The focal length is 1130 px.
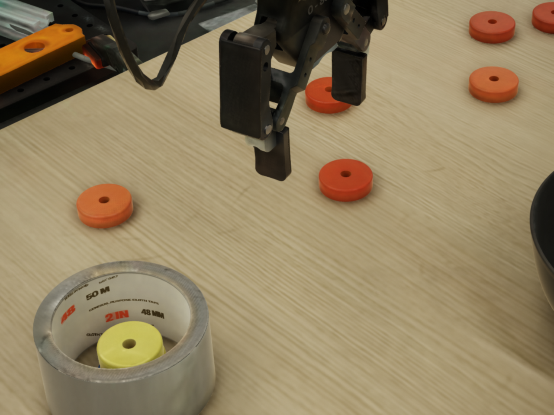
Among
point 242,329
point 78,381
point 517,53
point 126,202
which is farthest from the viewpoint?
point 517,53

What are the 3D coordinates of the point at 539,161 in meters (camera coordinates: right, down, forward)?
(0.182, -0.032, 0.783)

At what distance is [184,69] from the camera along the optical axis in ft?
2.944

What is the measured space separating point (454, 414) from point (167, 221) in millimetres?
241

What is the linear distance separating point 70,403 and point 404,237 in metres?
0.247

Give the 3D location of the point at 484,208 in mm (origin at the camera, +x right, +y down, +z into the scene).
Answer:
(137, 1, 746)

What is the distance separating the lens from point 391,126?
823 millimetres

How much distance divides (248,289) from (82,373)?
146 millimetres

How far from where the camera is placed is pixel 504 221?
2.410ft

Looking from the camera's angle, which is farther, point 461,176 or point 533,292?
point 461,176

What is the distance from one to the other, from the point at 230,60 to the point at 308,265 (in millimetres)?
164

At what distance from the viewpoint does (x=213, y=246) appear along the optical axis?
72.7cm

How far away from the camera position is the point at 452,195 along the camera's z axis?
758 millimetres

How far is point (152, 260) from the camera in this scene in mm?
719

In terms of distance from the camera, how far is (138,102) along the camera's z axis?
0.863 metres

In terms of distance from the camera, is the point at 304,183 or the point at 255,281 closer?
the point at 255,281

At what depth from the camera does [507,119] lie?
82.4cm

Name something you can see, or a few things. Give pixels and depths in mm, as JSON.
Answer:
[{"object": "spirit level", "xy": [50, 39], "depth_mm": 984}, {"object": "orange disc", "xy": [352, 180], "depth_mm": 758}]
